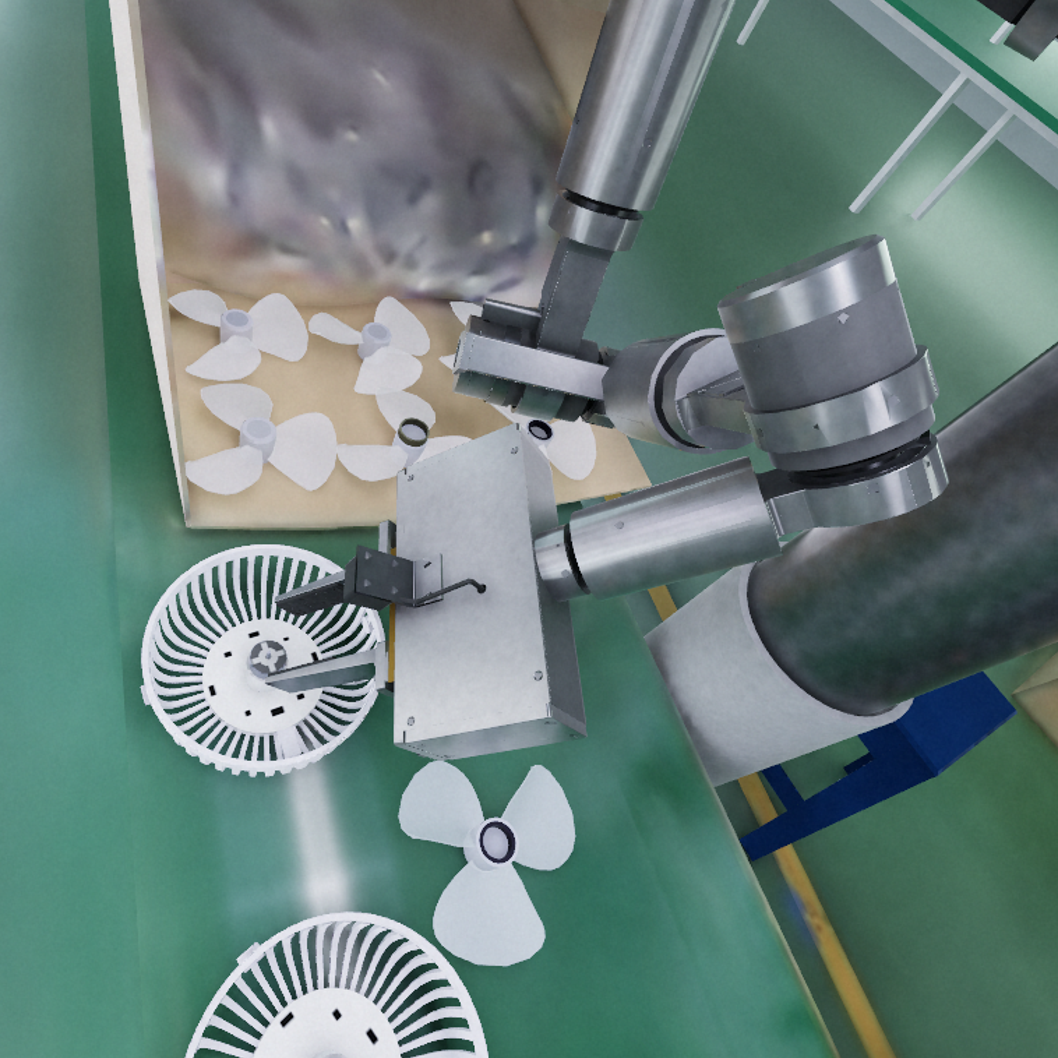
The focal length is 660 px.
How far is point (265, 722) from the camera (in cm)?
46.8
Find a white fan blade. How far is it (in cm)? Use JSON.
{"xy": [487, 885], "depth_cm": 44.7}
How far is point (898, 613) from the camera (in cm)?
41.2
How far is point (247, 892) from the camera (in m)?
0.417
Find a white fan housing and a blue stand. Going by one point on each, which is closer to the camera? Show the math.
White fan housing: pixel (358, 1022), depth ≈ 38.9 cm
Blue stand: pixel (935, 739), depth ≈ 106.5 cm
Comparison: 38.9 < 106.5
Closer to the camera: white fan housing
